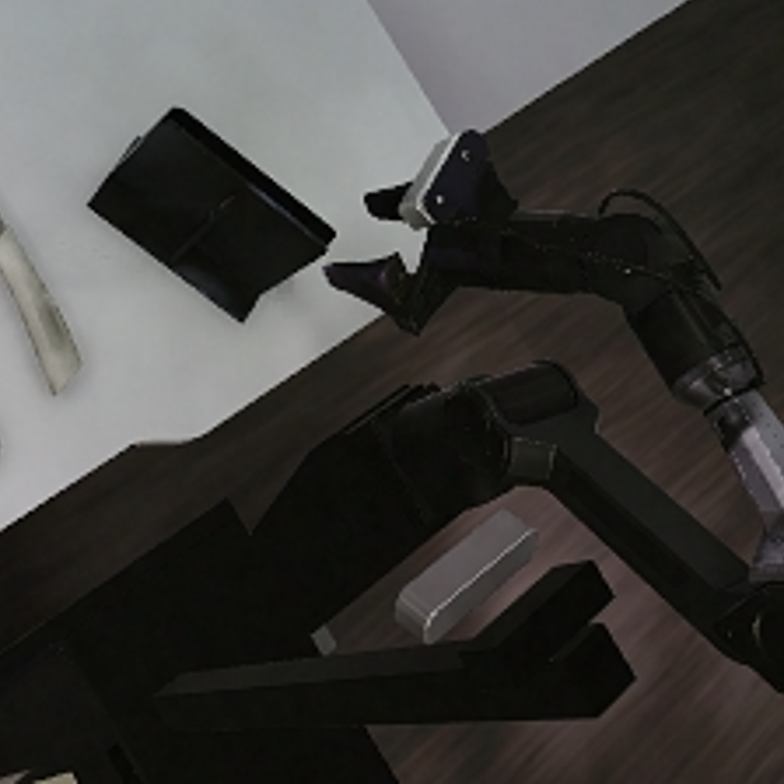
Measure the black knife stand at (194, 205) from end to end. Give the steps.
Physical size: about 16.2 cm
Endpoints: (126, 150), (286, 278)
Apparent size = sqrt((286 - 126)^2 + (278 - 150)^2) = 205 px
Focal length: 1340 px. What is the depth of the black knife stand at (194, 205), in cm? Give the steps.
Depth = focal length * physical size / apparent size = 1340 * 16.2 / 205 = 105.9 cm
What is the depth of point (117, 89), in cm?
111.4
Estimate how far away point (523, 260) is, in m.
0.91
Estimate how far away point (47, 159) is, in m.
1.06
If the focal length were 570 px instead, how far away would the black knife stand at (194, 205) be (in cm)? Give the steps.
Depth = focal length * physical size / apparent size = 570 * 16.2 / 205 = 45.0 cm
